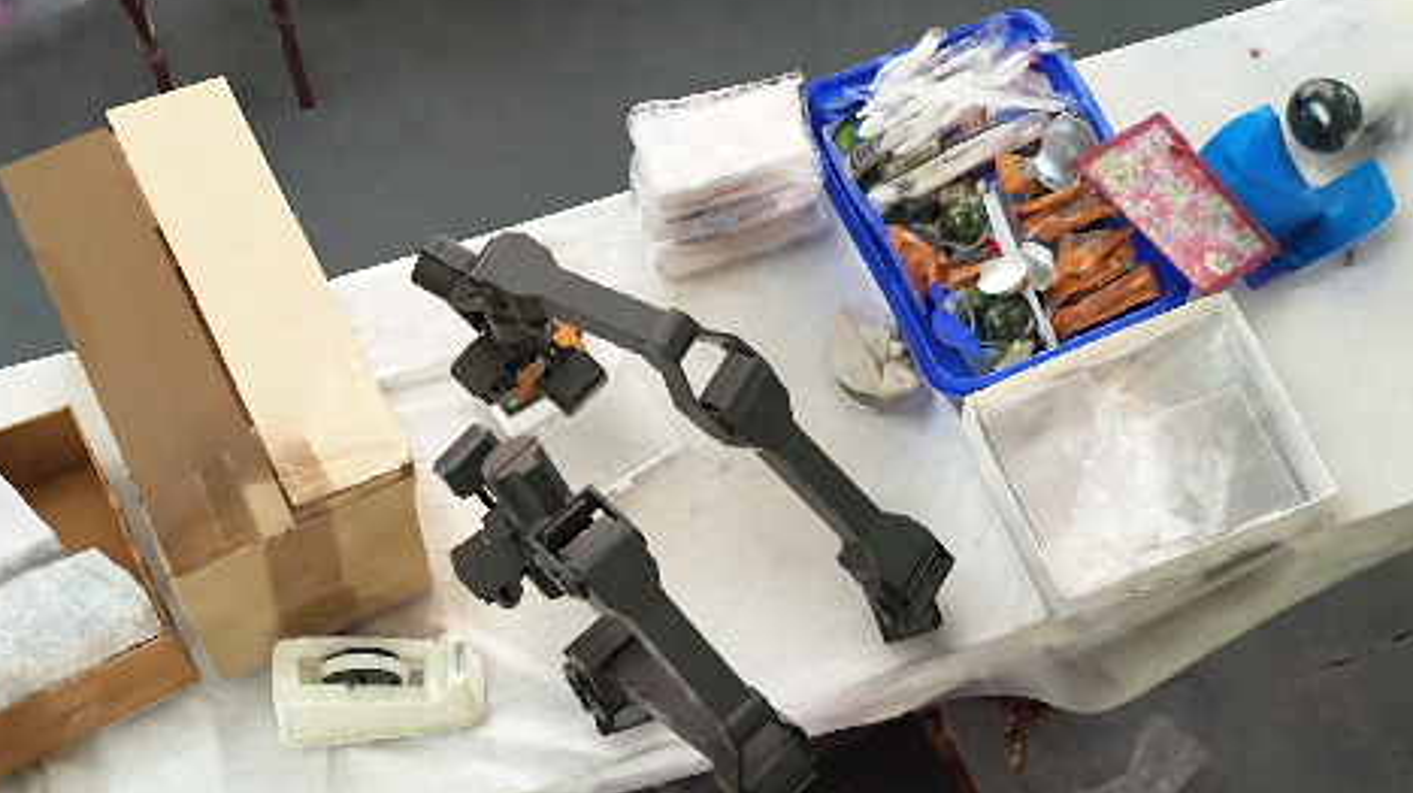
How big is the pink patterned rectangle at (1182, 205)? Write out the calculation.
Physical size ≈ 21.2 cm
Edges: (1113, 136), (1249, 272)
Apparent size = √((1249 - 1113)² + (272 - 136)²) = 192 px
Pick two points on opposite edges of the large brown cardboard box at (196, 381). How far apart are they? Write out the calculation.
Physical size ≈ 24.2 cm
Edges: (106, 423), (344, 315)
Apparent size = √((344 - 106)² + (423 - 315)²) = 261 px
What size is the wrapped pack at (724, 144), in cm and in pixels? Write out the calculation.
Physical size ≈ 18.7 cm
Edges: (639, 163), (810, 126)
Apparent size = √((810 - 639)² + (163 - 126)²) = 175 px
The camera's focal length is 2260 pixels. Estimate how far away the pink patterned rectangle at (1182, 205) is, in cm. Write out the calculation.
Depth = focal length · physical size / apparent size = 2260 · 21.2 / 192 = 249.5 cm
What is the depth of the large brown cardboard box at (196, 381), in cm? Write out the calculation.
Depth = focal length · physical size / apparent size = 2260 · 24.2 / 261 = 209.5 cm
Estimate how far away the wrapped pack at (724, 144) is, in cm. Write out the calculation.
Depth = focal length · physical size / apparent size = 2260 · 18.7 / 175 = 241.5 cm
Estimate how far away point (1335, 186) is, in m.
2.51
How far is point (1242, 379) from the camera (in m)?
2.41
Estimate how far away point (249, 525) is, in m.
2.06
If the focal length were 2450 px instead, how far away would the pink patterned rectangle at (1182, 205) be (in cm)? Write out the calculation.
Depth = focal length · physical size / apparent size = 2450 · 21.2 / 192 = 270.5 cm
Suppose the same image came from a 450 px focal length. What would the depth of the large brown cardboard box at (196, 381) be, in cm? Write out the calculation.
Depth = focal length · physical size / apparent size = 450 · 24.2 / 261 = 41.7 cm
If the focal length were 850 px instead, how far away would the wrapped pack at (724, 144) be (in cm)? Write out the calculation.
Depth = focal length · physical size / apparent size = 850 · 18.7 / 175 = 90.8 cm
